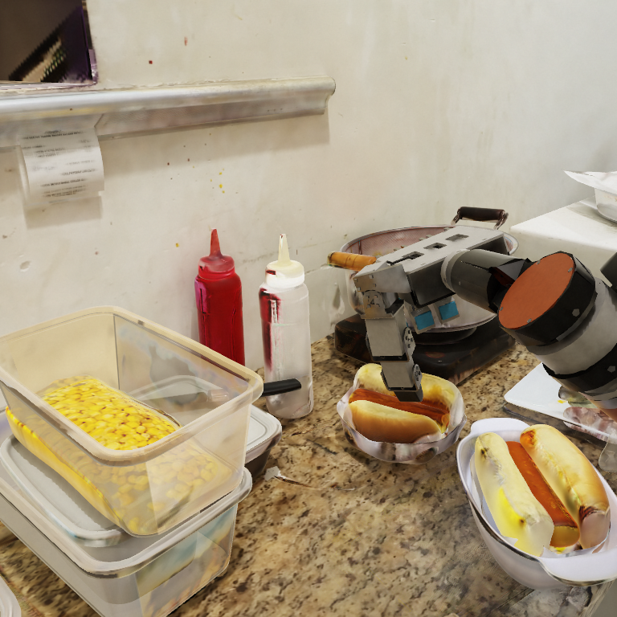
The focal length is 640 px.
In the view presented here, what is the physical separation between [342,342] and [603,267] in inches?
23.08

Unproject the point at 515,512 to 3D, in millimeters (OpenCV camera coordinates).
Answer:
(187, 185, 574)

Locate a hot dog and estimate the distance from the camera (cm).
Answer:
[399, 434], 72.4 cm

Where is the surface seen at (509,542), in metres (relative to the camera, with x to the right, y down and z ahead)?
(0.184, 0.214, 0.582)

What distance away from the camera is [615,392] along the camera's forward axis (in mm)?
432

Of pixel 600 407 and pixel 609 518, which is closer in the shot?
pixel 600 407

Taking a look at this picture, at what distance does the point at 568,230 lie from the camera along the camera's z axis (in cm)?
113.3

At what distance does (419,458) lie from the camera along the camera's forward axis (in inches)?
28.80

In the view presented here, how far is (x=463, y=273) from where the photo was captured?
20.70 inches

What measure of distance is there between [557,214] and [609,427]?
1.915ft

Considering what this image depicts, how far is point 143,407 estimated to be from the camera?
643mm

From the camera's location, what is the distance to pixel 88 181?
2.251 ft

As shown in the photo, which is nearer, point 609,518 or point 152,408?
point 609,518

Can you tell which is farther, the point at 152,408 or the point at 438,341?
the point at 438,341

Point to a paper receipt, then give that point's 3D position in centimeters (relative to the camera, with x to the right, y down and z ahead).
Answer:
(63, 156), at (-25.4, -15.8, 65.9)

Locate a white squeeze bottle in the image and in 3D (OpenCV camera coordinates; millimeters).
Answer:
(292,361), at (-20, 67, 805)

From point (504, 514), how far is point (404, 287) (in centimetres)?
23.0

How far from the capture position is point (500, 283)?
1.594ft

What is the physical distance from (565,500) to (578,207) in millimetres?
837

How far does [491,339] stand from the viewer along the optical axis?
0.952 m
